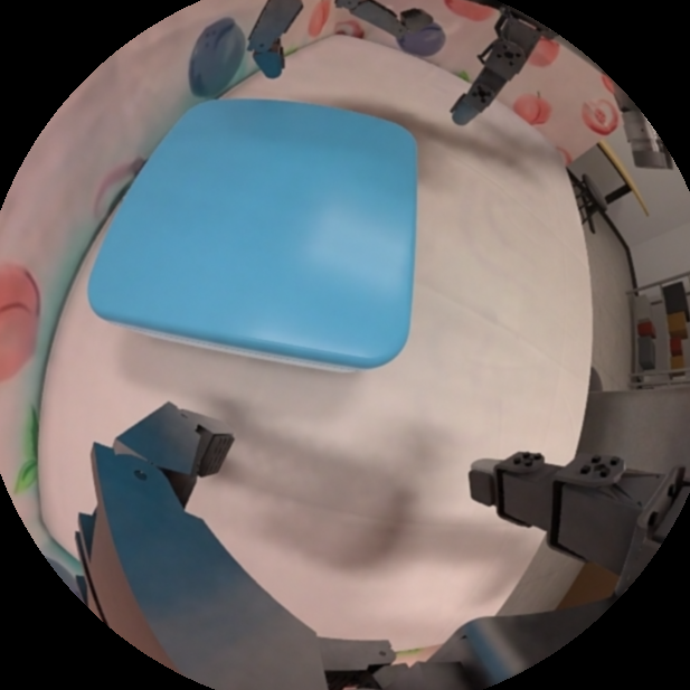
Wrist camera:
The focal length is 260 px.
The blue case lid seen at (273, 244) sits 11.2 cm from the camera.
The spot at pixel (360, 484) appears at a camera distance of 17.2 cm.
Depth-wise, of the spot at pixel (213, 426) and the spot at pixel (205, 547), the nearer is the spot at pixel (205, 547).
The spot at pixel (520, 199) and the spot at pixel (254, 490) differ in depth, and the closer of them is the spot at pixel (254, 490).
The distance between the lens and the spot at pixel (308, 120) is 12.7 cm.
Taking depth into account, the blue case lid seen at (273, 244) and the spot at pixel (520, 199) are 34.5 cm apart.
